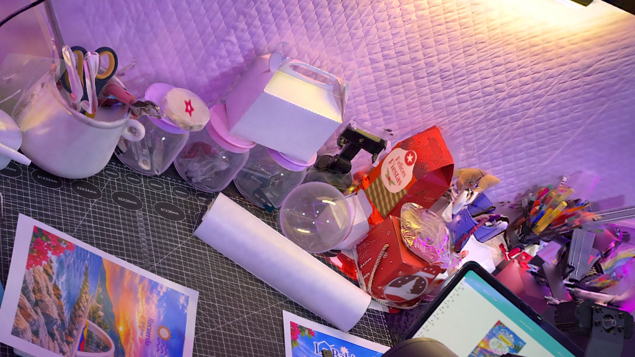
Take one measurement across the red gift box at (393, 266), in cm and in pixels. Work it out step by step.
Actual span: about 14.0 cm
Edges: (366, 237), (423, 298)
Apparent span = sqrt((423 - 366)^2 + (298 - 237)^2) = 83 px
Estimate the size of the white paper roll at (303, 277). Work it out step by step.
Actual span: about 30.3 cm
Edges: (204, 211), (361, 316)
Apparent span = sqrt((361 - 204)^2 + (316 - 211)^2) = 189 px
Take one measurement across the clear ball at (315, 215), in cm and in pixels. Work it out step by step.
Actual span: about 11.6 cm
Edges: (287, 196), (345, 236)
Apparent span = sqrt((345 - 287)^2 + (236 - 196)^2) = 70 px
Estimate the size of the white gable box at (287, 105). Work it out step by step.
Actual span: about 17.9 cm
Edges: (235, 84), (338, 126)
Apparent span = sqrt((338 - 235)^2 + (126 - 84)^2) = 111 px
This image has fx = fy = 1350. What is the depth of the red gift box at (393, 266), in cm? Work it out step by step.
Distance from the camera = focal length * actual span / apparent span = 1350 * 14.0 / 83 = 227.7 cm
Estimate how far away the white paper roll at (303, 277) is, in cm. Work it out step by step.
Distance from the camera = focal length * actual span / apparent span = 1350 * 30.3 / 189 = 216.4 cm
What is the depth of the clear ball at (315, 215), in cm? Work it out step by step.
Distance from the camera = focal length * actual span / apparent span = 1350 * 11.6 / 70 = 223.7 cm
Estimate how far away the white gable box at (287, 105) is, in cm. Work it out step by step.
Distance from the camera = focal length * actual span / apparent span = 1350 * 17.9 / 111 = 217.7 cm
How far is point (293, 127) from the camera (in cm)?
215.5
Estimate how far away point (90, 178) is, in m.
2.065
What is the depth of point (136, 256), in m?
2.016
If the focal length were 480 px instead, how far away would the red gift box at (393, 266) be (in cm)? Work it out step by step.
Distance from the camera = focal length * actual span / apparent span = 480 * 14.0 / 83 = 81.0 cm
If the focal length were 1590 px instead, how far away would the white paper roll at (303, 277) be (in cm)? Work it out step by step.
Distance from the camera = focal length * actual span / apparent span = 1590 * 30.3 / 189 = 254.9 cm
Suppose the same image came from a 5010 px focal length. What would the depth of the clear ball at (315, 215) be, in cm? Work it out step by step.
Distance from the camera = focal length * actual span / apparent span = 5010 * 11.6 / 70 = 830.2 cm
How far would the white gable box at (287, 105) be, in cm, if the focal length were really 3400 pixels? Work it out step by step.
Distance from the camera = focal length * actual span / apparent span = 3400 * 17.9 / 111 = 548.3 cm
